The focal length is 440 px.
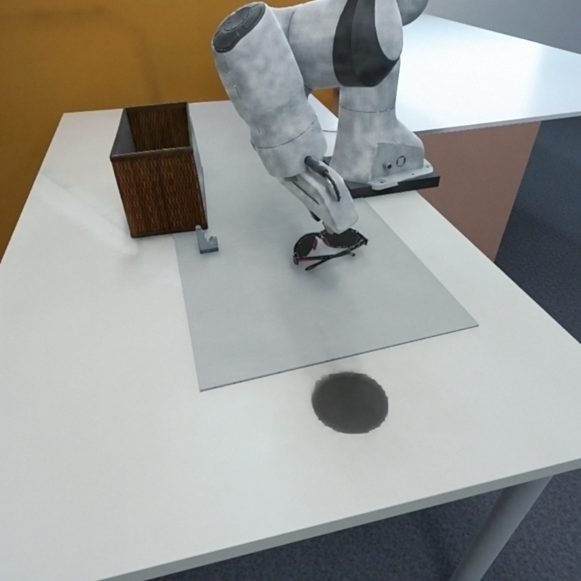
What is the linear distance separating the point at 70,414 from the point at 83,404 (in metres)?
0.02

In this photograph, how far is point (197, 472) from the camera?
45.0 centimetres

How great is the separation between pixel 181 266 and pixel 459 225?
1109 millimetres

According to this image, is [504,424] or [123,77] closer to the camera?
[504,424]

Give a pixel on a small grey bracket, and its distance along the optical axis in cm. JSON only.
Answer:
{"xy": [213, 246], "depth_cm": 74.8}

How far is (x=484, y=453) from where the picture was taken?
1.521 feet

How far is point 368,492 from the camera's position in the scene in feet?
1.42

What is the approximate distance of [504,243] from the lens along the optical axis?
2.10 m

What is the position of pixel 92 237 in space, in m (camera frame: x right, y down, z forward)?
(-0.357, -0.095, 0.800)

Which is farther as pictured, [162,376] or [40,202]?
[40,202]

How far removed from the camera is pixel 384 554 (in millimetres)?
1058

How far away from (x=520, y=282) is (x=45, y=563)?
1915mm

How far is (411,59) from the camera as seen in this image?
6.383 ft

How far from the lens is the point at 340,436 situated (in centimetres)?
48.0

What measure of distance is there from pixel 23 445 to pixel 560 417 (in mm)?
590

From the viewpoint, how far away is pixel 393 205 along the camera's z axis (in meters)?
0.89

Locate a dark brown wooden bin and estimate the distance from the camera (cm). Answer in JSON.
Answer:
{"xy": [155, 152], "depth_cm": 70.8}

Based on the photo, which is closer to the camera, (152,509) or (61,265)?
(152,509)

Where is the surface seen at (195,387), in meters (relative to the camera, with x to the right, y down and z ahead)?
(-0.114, 0.117, 0.534)
